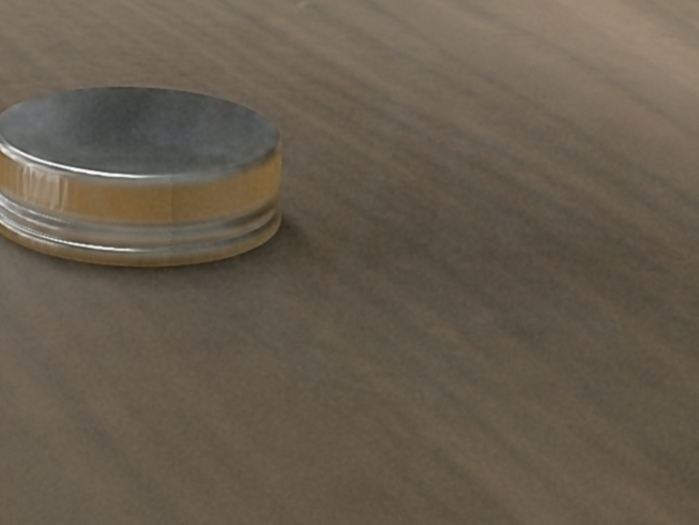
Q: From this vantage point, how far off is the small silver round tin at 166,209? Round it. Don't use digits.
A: Twenty-two inches
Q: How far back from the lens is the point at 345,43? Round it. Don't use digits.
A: Twenty-six inches
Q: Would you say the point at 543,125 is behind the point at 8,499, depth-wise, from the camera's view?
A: Yes
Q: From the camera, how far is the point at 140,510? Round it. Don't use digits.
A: Nineteen inches
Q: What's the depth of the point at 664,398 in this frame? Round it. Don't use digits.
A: Twenty-one inches
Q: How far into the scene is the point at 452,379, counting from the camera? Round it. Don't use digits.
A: Twenty-one inches
